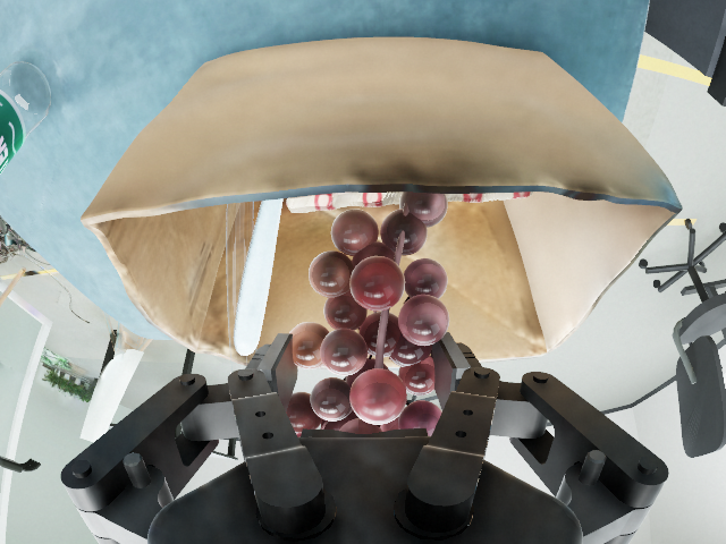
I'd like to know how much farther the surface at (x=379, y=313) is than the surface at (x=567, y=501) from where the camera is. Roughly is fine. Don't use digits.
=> nine centimetres
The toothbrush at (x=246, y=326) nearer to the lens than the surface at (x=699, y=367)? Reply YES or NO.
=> YES
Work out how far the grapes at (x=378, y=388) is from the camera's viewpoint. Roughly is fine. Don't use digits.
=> eleven centimetres
